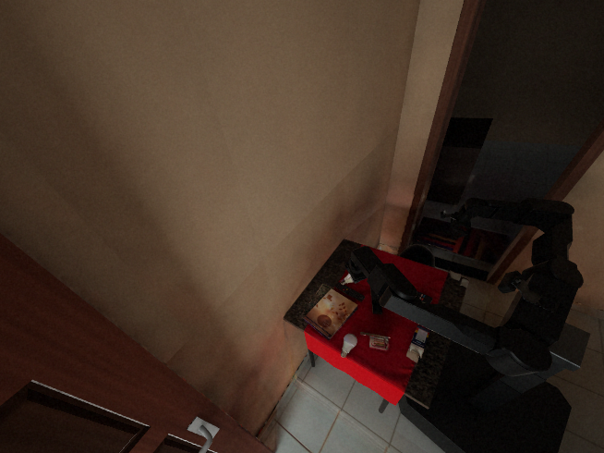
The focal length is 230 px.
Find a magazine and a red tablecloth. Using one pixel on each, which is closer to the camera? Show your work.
Magazine: pixel (341, 306), depth ~ 119.1 cm
Red tablecloth: pixel (389, 370), depth ~ 96.0 cm
Depths: 96.0 < 119.1
Answer: red tablecloth
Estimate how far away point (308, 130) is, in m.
0.860
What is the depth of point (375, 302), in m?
1.168
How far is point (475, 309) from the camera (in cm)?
183.5
